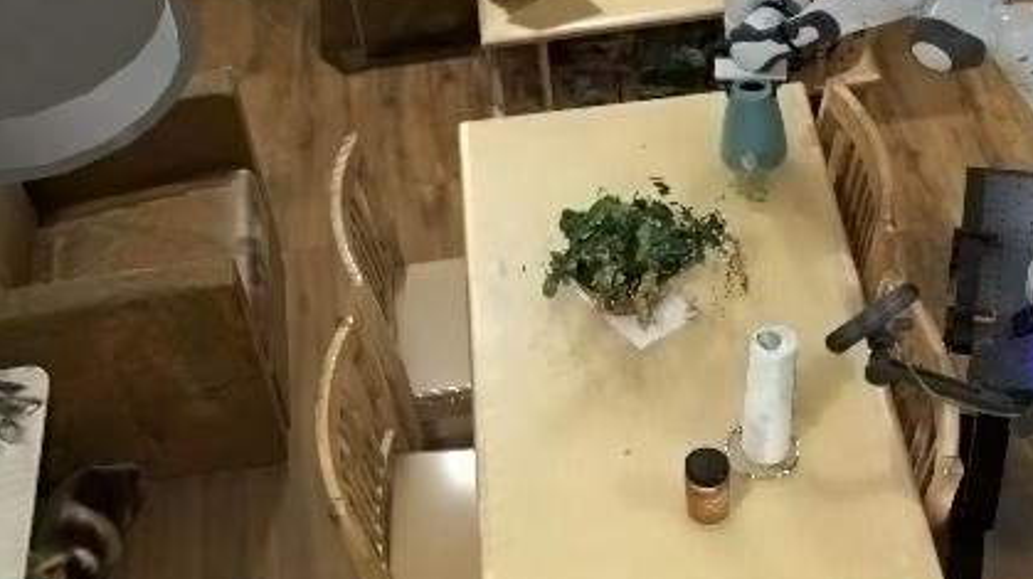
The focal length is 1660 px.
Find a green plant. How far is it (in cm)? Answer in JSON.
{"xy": [629, 252], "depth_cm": 311.5}
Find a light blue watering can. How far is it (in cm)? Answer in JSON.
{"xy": [753, 114], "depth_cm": 326.7}
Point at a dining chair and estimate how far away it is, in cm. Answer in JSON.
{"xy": [440, 567], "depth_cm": 323.6}
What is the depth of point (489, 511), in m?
2.95
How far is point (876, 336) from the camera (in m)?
2.57
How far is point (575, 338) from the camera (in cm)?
320.3
